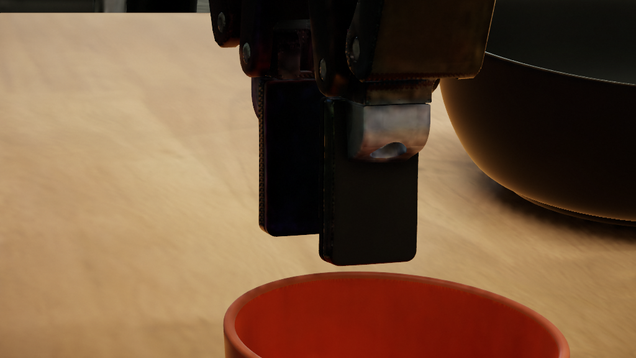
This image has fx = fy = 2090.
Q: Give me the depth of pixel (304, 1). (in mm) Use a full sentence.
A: Pixel (304, 1) is at a depth of 497 mm.
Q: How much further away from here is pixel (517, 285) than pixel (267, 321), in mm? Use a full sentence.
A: Relative to the camera, pixel (517, 285) is deeper than pixel (267, 321) by 266 mm.
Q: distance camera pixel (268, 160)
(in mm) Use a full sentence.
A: Relative to the camera, pixel (268, 160) sits at a depth of 501 mm.
